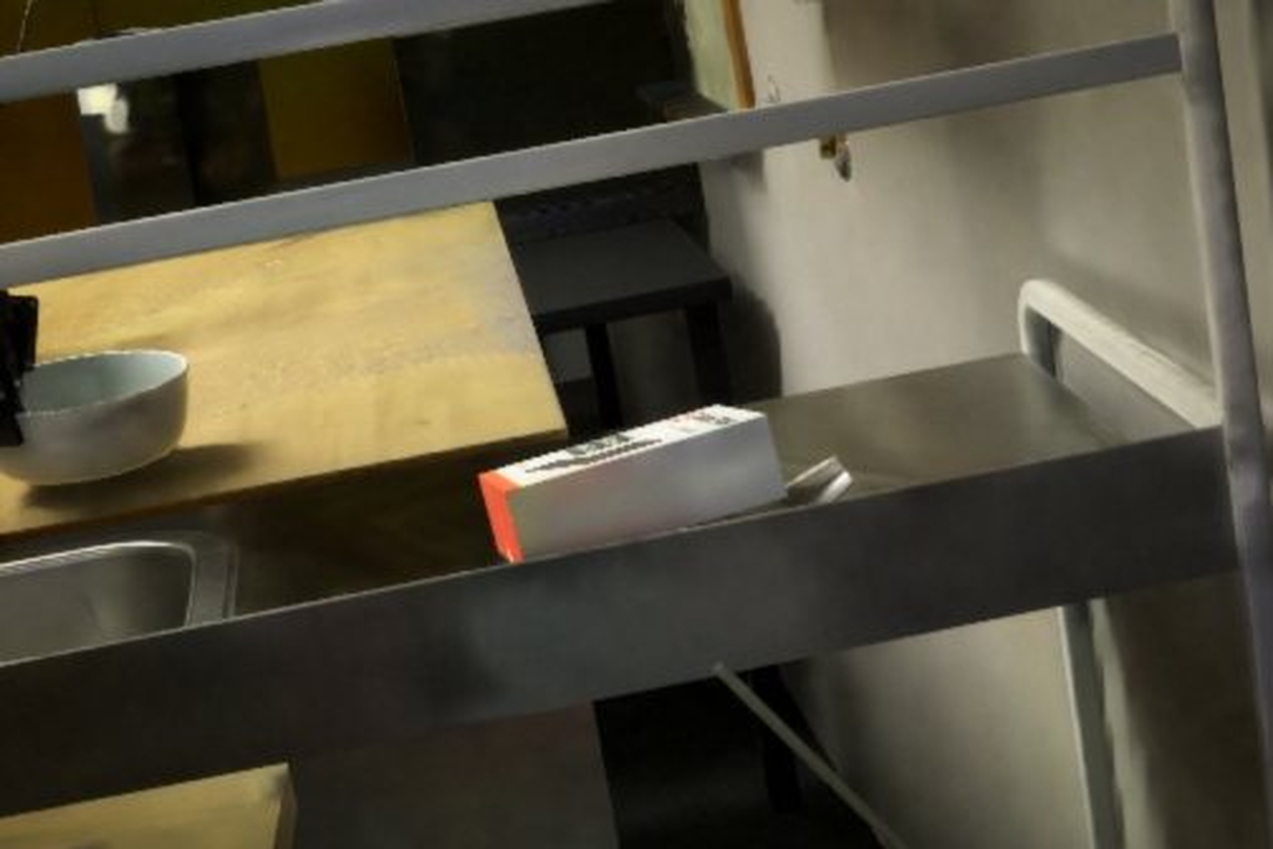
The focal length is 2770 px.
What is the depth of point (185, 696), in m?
1.574
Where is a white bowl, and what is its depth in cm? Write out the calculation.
Position in the image: (135, 413)
Endpoints: (15, 418), (186, 418)
Apparent size = 186 - 15 = 171 px
True size ≈ 13.6 cm
Depth = focal length * true size / apparent size = 2770 * 13.6 / 171 = 220.3 cm
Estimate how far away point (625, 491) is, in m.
1.619
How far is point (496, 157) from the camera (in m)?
1.526
